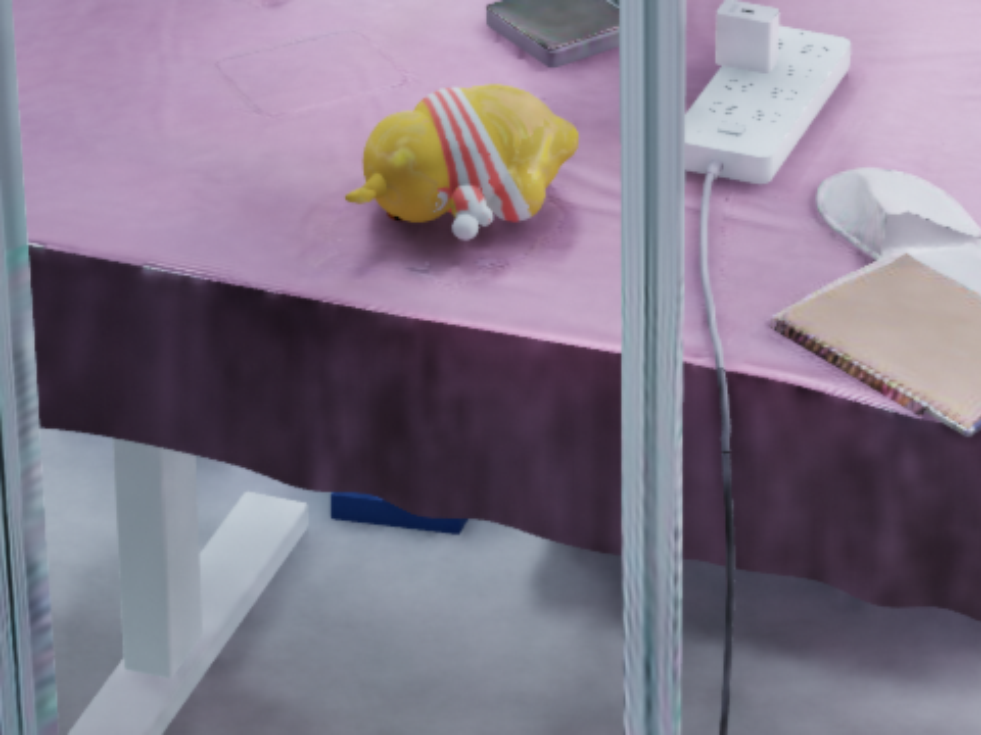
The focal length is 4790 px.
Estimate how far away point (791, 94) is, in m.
4.081
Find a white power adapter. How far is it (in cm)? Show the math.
Location: (746, 43)
Edges: (715, 36), (778, 36)
Apparent size = 778 - 715 = 63 px
Physical size ≈ 5.5 cm
Depth = focal length * physical size / apparent size = 4790 * 5.5 / 63 = 418.2 cm
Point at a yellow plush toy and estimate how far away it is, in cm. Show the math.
Location: (462, 168)
Edges: (378, 124), (545, 188)
Apparent size = sqrt((545 - 378)^2 + (188 - 124)^2) = 179 px
Physical size ≈ 14.6 cm
Depth = focal length * physical size / apparent size = 4790 * 14.6 / 179 = 390.7 cm
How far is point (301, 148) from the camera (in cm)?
404.8
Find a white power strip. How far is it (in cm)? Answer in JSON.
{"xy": [787, 101], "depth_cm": 407.2}
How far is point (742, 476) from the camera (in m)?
3.785
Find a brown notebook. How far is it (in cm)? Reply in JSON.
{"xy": [908, 317], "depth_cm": 380.9}
